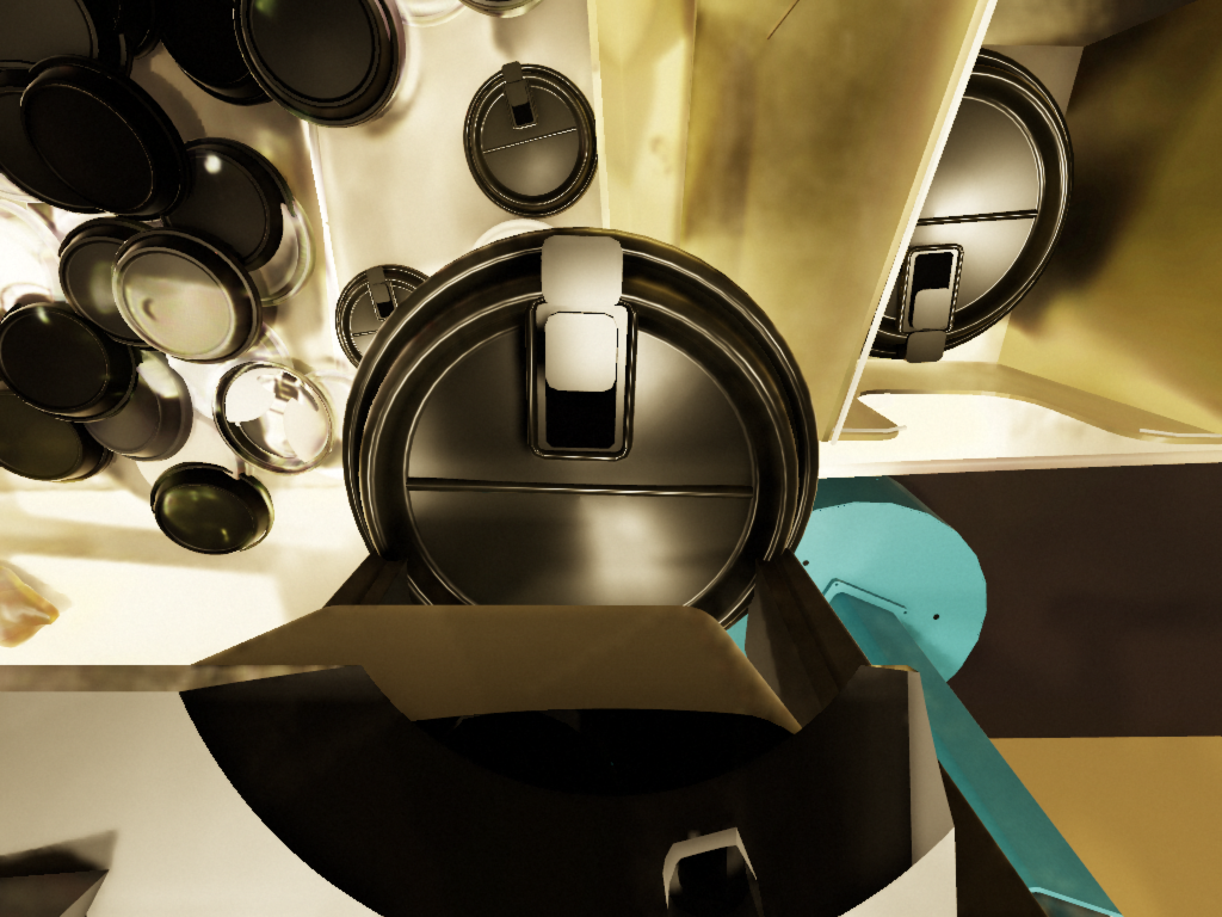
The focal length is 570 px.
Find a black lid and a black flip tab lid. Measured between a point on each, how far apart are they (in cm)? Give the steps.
Black lid: at (285, 39), depth ≈ 32.7 cm
Black flip tab lid: at (659, 418), depth ≈ 9.9 cm
Offset across the image ≈ 30.1 cm
Depth offset = 32.7 - 9.9 = 22.8 cm
Total distance = √(offset across the image² + depth offset²) = √(30.1² + 22.8²) = 37.8 cm
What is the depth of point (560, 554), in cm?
10.8
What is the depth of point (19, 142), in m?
0.340
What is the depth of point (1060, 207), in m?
0.171
